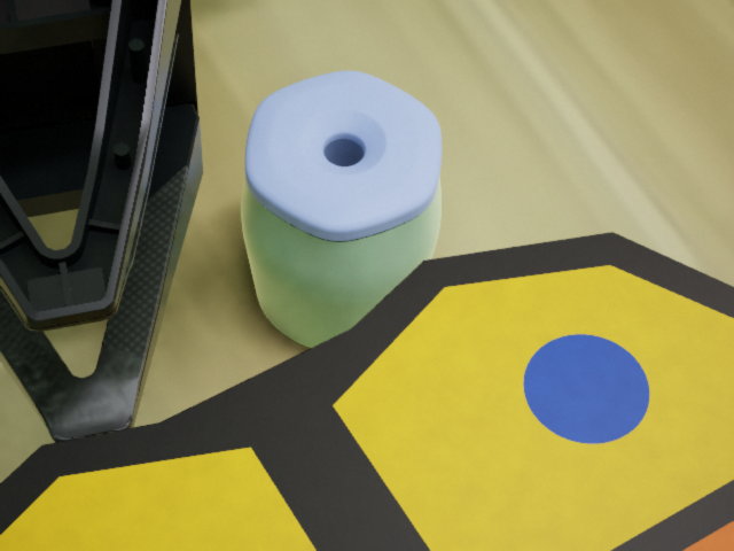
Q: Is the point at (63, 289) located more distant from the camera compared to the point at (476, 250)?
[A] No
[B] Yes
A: [A]
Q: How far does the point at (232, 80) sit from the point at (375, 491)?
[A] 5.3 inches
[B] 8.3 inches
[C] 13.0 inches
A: [B]
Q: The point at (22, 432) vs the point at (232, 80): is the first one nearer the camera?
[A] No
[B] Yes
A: [B]
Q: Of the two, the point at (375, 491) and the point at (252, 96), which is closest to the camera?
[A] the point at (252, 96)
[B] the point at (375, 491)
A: [B]
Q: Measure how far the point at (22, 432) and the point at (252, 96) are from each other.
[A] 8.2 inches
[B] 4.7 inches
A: [B]
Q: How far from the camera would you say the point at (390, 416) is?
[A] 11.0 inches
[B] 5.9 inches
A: [A]
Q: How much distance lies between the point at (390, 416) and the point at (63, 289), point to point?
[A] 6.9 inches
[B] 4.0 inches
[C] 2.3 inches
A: [C]
